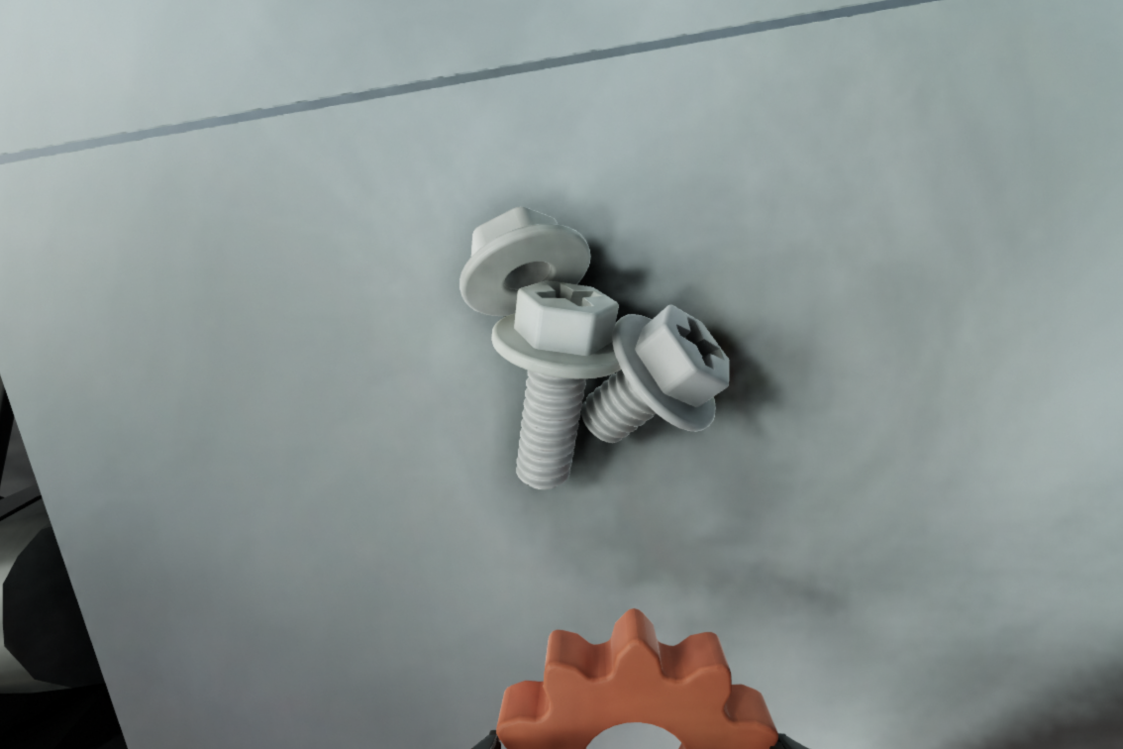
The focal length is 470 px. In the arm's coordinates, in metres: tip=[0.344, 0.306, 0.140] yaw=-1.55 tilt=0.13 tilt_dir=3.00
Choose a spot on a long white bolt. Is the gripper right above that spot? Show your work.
Long white bolt: pixel (562, 354)
Going straight down, the gripper lands at: (619, 583)
Error right in the picture ~ -0.014 m
Error up in the picture ~ 0.075 m
Picture right, in the arm's axes = (cos(yaw), sin(yaw)) = (cos(-1.55), sin(-1.55)) = (0.021, -1.000)
Picture up, in the arm's axes = (-sin(yaw), cos(yaw)) = (1.000, 0.021)
Move = error right * picture right + error up * picture up = -0.014 * (0.021, -1.000) + 0.075 * (1.000, 0.021) = (0.075, 0.016) m
Goal = tip + move = (0.344, 0.306) + (0.075, 0.016) = (0.419, 0.322) m
Length of the move = sqrt(0.075**2 + 0.016**2) = 0.077 m
Lined up (within 0.02 m)? 0.077 >= 0.02, so no
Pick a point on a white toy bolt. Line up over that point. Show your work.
White toy bolt: pixel (682, 385)
Going straight down, the gripper lands at: (619, 583)
Error right in the picture ~ 0.012 m
Error up in the picture ~ 0.069 m
Picture right, in the arm's axes = (cos(yaw), sin(yaw)) = (cos(-1.55), sin(-1.55)) = (0.021, -1.000)
Picture up, in the arm's axes = (-sin(yaw), cos(yaw)) = (1.000, 0.021)
Move = error right * picture right + error up * picture up = 0.012 * (0.021, -1.000) + 0.069 * (1.000, 0.021) = (0.069, -0.011) m
Goal = tip + move = (0.344, 0.306) + (0.069, -0.011) = (0.413, 0.295) m
Length of the move = sqrt(0.069**2 + (-0.011)**2) = 0.070 m
Lined up before the move (within 0.02 m)? 0.070 >= 0.02, so no
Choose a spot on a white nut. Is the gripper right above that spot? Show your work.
White nut: pixel (530, 237)
Going straight down, the gripper lands at: (619, 583)
Error right in the picture ~ -0.021 m
Error up in the picture ~ 0.101 m
Picture right, in the arm's axes = (cos(yaw), sin(yaw)) = (cos(-1.55), sin(-1.55)) = (0.021, -1.000)
Picture up, in the arm's axes = (-sin(yaw), cos(yaw)) = (1.000, 0.021)
Move = error right * picture right + error up * picture up = -0.021 * (0.021, -1.000) + 0.101 * (1.000, 0.021) = (0.101, 0.023) m
Goal = tip + move = (0.344, 0.306) + (0.101, 0.023) = (0.445, 0.329) m
Length of the move = sqrt(0.101**2 + 0.023**2) = 0.104 m
Lined up (within 0.02 m)? 0.104 >= 0.02, so no
